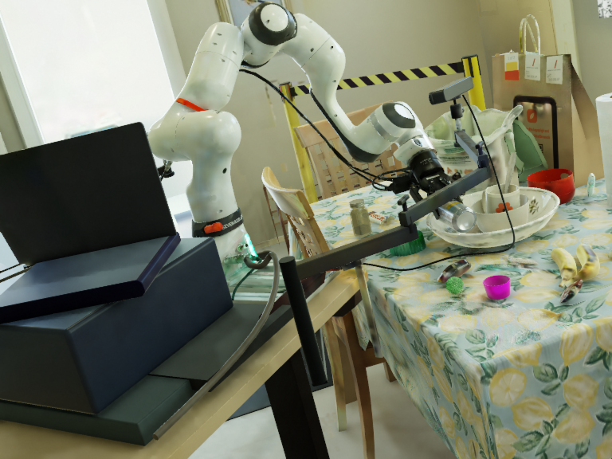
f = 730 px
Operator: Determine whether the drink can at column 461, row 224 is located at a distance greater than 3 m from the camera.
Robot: No.
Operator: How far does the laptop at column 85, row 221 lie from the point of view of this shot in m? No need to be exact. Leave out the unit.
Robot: 1.5
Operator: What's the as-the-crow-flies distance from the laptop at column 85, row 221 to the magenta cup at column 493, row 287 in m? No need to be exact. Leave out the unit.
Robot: 0.8
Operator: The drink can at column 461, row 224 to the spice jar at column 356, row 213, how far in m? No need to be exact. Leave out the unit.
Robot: 0.4
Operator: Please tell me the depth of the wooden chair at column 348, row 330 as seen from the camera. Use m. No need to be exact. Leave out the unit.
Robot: 2.1
